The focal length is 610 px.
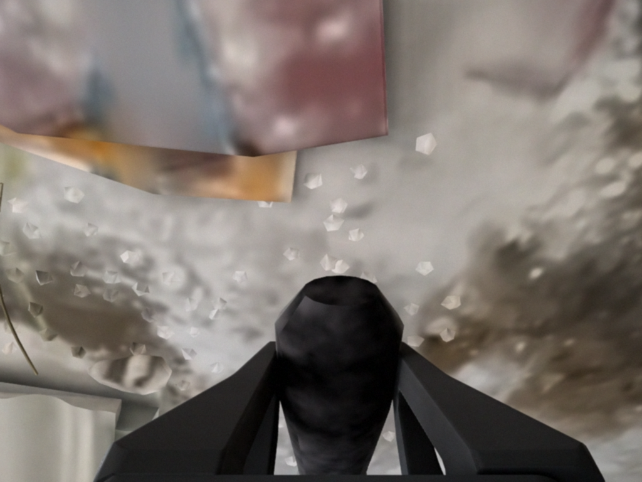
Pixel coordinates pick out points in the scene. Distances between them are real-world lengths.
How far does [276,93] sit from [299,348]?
74mm

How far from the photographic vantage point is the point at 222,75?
170mm

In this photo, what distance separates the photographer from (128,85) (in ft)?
0.560

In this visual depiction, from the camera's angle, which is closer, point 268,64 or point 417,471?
point 417,471

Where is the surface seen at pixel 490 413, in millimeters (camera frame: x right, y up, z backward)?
(30, -31, -109)

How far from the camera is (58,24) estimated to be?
6.31 inches

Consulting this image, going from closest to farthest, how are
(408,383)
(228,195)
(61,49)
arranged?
(408,383) → (61,49) → (228,195)

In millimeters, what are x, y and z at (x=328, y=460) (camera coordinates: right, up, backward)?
(2, -63, -174)

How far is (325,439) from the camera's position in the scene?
0.165m

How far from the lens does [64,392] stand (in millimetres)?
254

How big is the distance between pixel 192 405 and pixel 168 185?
101mm

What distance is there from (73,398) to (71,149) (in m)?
0.113

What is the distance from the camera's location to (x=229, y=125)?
17.8 centimetres

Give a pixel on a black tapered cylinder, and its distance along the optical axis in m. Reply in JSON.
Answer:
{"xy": [342, 333], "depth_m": 0.140}

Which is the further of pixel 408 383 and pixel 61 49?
pixel 61 49

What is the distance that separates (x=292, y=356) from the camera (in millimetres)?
146

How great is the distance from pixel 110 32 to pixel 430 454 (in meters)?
0.137

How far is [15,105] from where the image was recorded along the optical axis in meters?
0.174
